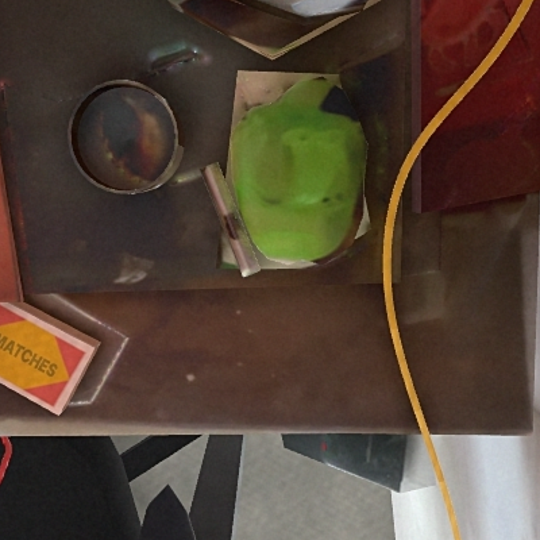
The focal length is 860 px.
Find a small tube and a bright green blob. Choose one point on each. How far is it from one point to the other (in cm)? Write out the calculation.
Small tube: at (239, 234), depth ≈ 34.6 cm
Bright green blob: at (309, 195), depth ≈ 34.1 cm
Offset across the image ≈ 3.2 cm
Depth offset = 34.6 - 34.1 = 0.5 cm
Distance = sqrt(offset across the image^2 + depth offset^2) = sqrt(3.2^2 + 0.5^2) = 3.2 cm
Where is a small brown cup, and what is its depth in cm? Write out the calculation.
Location: (150, 137)
Opposite edges: (83, 97), (167, 180)
Size in the image = sqrt((167 - 83)^2 + (180 - 97)^2) = 118 px
Actual size ≈ 4.4 cm
Depth = focal length * actual size / size in the image = 860 * 4.4 / 118 = 32.1 cm
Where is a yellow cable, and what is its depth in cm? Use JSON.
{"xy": [390, 213], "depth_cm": 32.6}
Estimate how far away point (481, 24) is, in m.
0.33
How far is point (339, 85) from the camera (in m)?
0.34
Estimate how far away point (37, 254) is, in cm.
36.1
